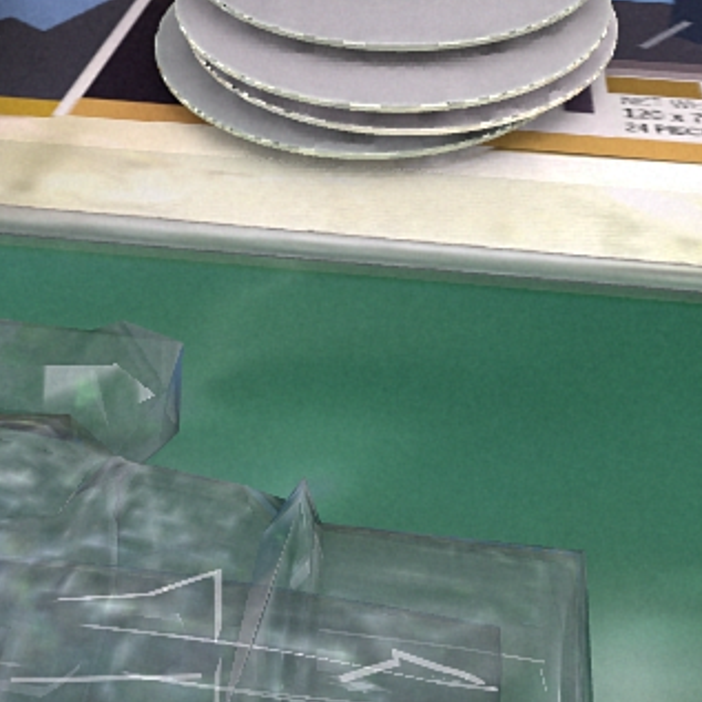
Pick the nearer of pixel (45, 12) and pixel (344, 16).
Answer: pixel (344, 16)
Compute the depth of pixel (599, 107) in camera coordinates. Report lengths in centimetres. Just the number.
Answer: 32.1
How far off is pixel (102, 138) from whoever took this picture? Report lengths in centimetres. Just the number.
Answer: 31.6
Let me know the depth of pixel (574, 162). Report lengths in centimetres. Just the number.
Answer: 29.8
